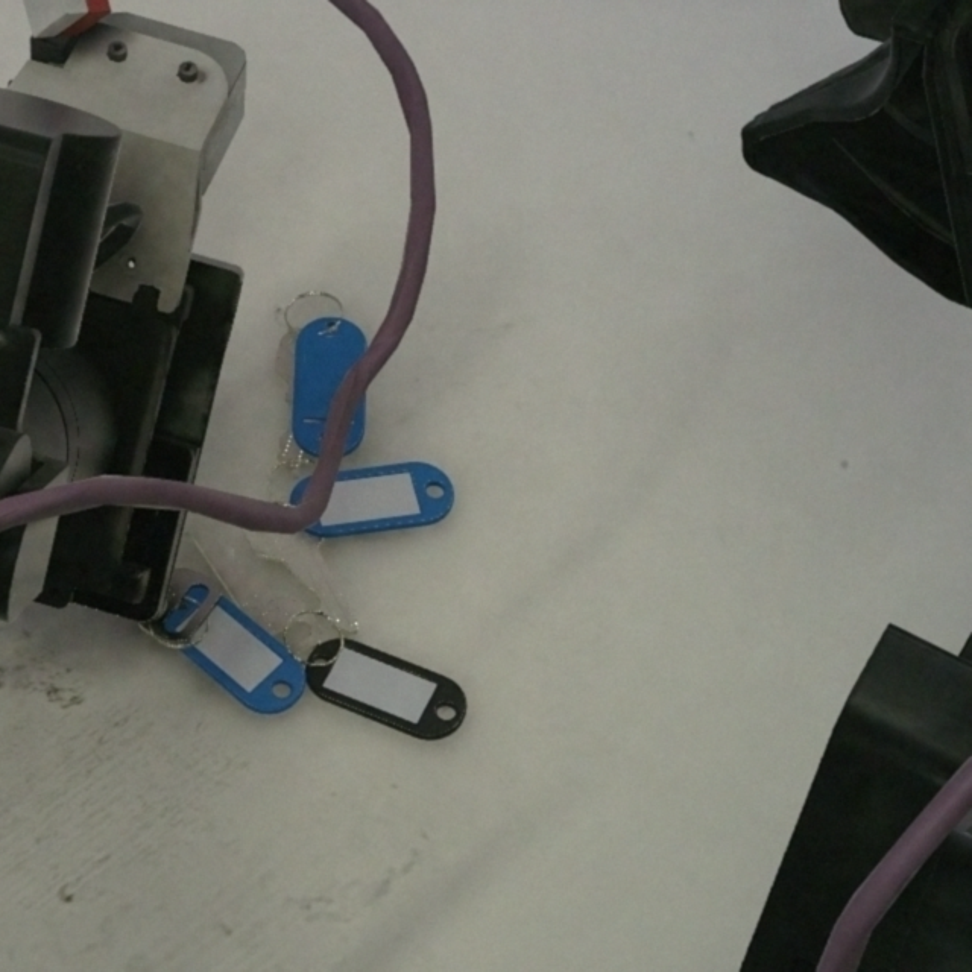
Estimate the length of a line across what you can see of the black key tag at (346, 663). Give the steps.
Actual span ≈ 8.2 cm
Edges: (224, 588), (454, 731)
Span in pixels = √((454 - 224)² + (731 - 588)²) = 271 px
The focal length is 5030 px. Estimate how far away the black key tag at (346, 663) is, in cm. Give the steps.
Distance from the camera = focal length · actual span / span in pixels = 5030 · 8.2 / 271 = 152.2 cm
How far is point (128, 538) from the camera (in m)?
1.385
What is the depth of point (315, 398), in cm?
151.3
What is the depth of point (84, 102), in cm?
134.0
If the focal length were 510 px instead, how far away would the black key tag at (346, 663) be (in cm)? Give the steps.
Distance from the camera = focal length · actual span / span in pixels = 510 · 8.2 / 271 = 15.4 cm
